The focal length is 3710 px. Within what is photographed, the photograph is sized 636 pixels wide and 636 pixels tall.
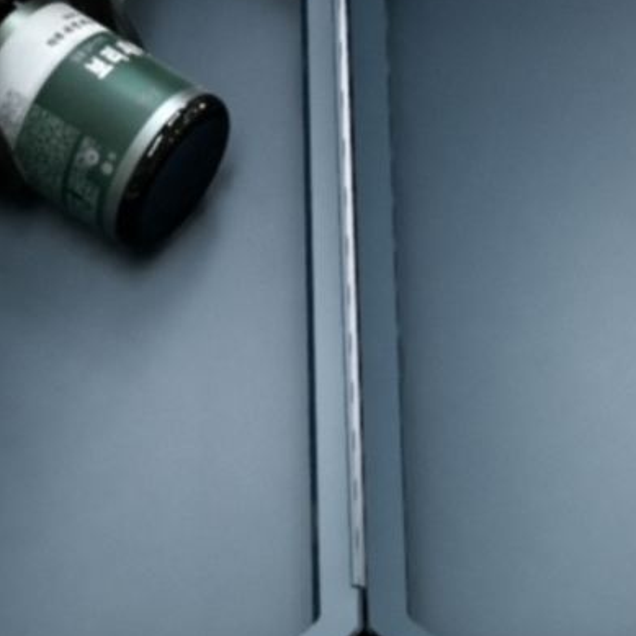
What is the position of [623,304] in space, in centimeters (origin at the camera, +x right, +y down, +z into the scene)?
(11.0, -0.5, 133.4)

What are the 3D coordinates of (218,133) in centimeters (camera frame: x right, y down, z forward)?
(-3.6, -6.7, 134.6)

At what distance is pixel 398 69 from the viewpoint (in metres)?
1.41

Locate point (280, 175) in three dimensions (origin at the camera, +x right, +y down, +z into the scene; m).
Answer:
(-0.014, -0.053, 1.386)

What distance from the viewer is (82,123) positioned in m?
1.32

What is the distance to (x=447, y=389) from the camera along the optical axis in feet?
4.32

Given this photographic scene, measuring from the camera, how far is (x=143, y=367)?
4.365ft

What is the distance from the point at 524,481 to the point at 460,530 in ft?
0.10

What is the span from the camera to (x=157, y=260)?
1359 mm

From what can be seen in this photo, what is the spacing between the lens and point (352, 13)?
138.6 centimetres

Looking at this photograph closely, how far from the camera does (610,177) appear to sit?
4.492ft

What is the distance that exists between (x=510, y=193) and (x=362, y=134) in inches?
2.41

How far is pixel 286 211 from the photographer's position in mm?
1376

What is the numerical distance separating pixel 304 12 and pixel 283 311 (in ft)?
0.41

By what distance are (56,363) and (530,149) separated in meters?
0.20

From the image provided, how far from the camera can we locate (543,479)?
1.29 meters
